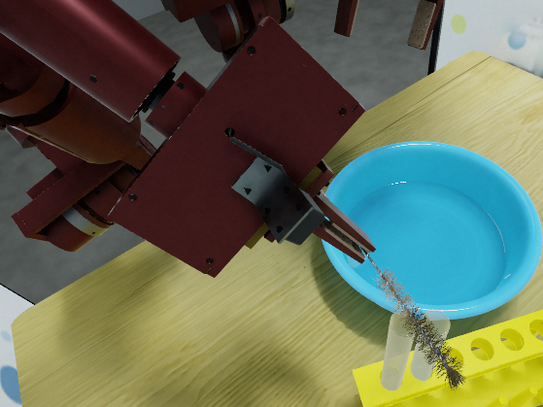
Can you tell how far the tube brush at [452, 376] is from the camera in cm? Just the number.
18.5
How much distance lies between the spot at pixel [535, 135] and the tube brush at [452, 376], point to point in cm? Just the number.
59.7
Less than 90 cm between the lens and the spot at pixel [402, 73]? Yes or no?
no
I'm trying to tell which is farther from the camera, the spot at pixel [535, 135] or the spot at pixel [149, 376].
spot at pixel [535, 135]
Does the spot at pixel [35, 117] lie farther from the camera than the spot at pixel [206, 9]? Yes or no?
no
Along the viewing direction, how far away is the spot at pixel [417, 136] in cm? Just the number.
66.3
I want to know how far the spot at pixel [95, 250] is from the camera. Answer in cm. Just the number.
165.2
